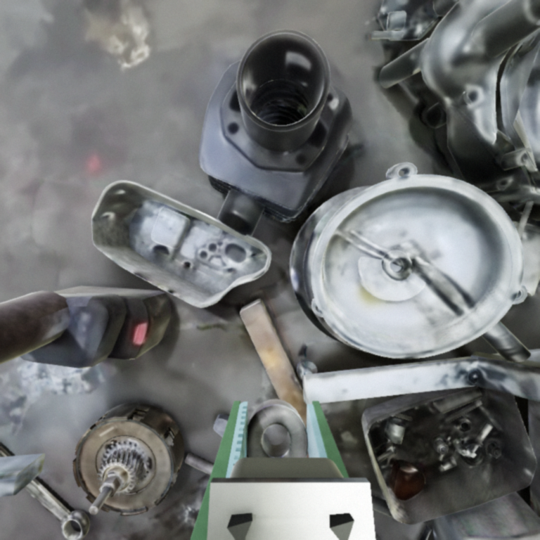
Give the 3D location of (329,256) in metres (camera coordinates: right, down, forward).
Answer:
(0.053, -0.012, 0.236)

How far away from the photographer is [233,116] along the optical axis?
241mm

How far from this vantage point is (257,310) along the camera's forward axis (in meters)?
0.311

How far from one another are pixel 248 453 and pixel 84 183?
14.17 inches

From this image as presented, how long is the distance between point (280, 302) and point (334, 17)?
1.145ft

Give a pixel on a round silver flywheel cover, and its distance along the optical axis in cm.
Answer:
(380,226), 22.2 cm

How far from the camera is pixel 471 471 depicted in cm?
33.5

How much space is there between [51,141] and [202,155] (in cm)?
23.2

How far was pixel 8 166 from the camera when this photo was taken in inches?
13.11

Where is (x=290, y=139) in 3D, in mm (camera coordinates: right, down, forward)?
(16, -106, 215)

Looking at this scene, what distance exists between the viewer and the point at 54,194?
33.4cm

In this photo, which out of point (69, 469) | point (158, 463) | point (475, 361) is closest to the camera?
point (475, 361)

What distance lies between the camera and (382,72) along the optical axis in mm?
304

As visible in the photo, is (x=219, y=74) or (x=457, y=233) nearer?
(x=457, y=233)

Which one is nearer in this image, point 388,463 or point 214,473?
point 214,473

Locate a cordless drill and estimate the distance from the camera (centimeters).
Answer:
(129, 317), 28.2 centimeters

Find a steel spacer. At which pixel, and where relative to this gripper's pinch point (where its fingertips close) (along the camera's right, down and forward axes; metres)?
(273,409), offset (-0.002, -0.006, 0.002)

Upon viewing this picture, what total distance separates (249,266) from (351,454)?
0.283 metres

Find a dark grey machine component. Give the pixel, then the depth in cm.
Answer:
(278, 155), 24.2 cm

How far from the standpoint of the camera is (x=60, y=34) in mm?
321

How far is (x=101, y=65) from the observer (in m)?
0.323
